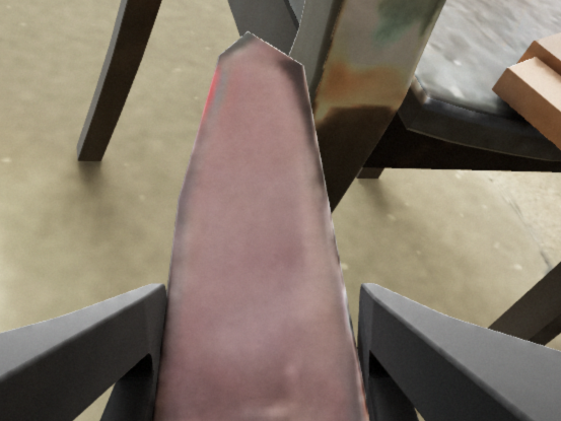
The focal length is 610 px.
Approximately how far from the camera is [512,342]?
0.07 meters

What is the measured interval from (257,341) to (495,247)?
0.87m

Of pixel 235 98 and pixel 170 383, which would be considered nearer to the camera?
pixel 170 383

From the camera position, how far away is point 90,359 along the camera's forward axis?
0.243 feet

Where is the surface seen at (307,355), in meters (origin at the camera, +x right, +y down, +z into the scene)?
(0.005, 0.026, 0.108)

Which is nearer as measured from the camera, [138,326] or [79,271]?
[138,326]

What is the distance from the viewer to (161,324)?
0.362 feet

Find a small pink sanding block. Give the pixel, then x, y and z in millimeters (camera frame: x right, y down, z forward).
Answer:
(268, 325), at (-2, 21, 111)

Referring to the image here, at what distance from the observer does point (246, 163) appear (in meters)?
0.13

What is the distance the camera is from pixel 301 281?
11.6 cm

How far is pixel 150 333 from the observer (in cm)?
10.1

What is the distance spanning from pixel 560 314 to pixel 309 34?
46.0 centimetres

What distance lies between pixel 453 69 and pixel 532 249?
0.76 meters

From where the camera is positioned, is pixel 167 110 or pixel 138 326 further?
pixel 167 110

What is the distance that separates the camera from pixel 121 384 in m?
0.10

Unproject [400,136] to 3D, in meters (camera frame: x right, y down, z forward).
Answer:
(0.061, -0.038, 0.310)

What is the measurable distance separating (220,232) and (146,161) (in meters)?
0.72

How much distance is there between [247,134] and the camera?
136 mm
